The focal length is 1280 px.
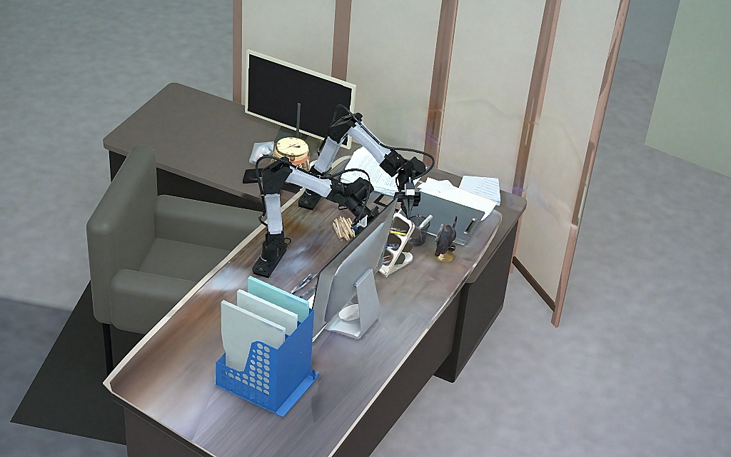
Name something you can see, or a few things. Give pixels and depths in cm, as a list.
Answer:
- dark brown ornament (441, 238): 492.4 cm
- blue file tray (282, 368): 425.7 cm
- white sheets (470, 198): 536.9 cm
- silver computer monitor (331, 293): 443.8 cm

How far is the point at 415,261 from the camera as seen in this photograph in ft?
16.489

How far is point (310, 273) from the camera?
492.7 centimetres

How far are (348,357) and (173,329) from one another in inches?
25.39

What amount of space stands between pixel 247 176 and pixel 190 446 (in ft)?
5.266

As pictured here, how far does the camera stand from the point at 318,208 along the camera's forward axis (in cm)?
525.0

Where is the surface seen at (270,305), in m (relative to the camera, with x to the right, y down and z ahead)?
(-0.318, 0.256, 4.277)

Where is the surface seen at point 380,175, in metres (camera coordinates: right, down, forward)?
(0.065, -0.225, 5.422)

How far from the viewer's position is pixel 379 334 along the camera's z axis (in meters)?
4.690

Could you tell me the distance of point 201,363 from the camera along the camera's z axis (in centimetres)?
451.5

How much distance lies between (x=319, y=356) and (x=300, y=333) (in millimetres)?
314

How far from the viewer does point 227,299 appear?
4782 millimetres

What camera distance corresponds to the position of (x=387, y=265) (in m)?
4.927

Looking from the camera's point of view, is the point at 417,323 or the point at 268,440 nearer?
the point at 268,440

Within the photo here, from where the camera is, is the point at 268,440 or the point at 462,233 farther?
the point at 462,233

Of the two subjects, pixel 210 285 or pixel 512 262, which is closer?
pixel 210 285

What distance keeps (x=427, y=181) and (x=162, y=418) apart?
1.701 meters

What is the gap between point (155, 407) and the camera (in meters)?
4.338
